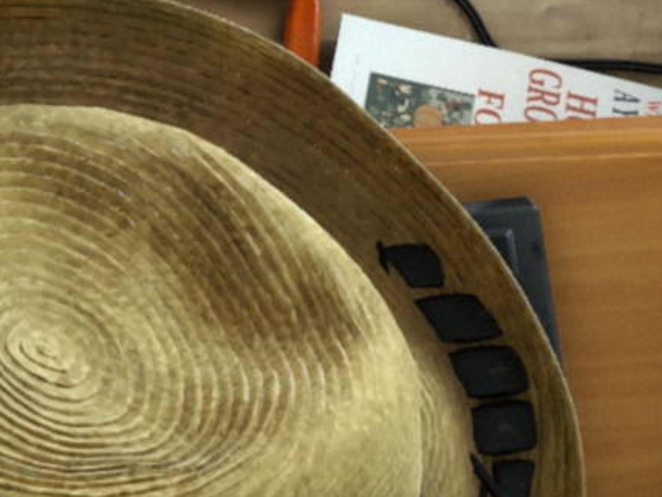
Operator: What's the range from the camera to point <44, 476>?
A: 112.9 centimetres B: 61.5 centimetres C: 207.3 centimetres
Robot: B
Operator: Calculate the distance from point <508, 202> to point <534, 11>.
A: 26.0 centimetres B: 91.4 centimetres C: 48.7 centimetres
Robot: C
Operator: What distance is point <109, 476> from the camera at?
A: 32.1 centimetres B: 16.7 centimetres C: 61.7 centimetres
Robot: C
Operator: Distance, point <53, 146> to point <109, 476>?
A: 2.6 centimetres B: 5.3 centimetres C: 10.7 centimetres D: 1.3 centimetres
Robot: C
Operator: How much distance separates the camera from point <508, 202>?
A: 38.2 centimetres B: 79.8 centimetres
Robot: B
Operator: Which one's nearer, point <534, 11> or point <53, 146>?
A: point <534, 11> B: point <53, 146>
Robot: B
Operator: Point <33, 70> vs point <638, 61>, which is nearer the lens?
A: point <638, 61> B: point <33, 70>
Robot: B
